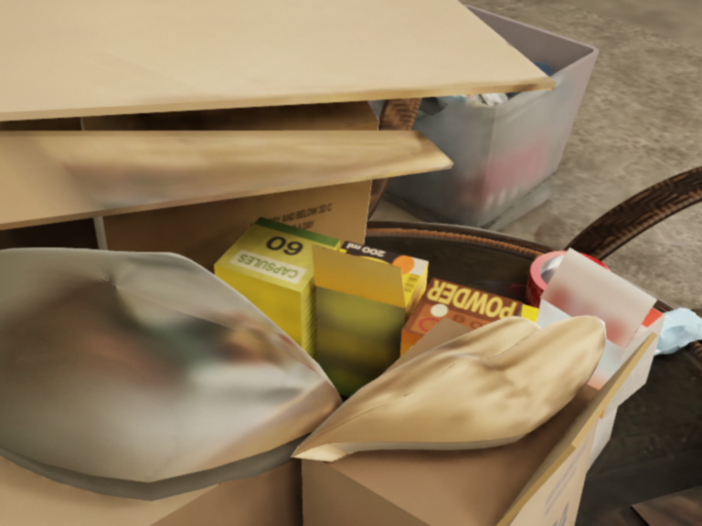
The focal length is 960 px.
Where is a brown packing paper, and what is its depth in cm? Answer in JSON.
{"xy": [423, 400], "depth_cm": 65.3}
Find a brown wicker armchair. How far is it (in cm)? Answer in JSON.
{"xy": [598, 245], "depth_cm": 144.3}
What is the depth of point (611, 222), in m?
1.460
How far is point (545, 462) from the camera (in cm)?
64.7
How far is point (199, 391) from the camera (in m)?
0.652
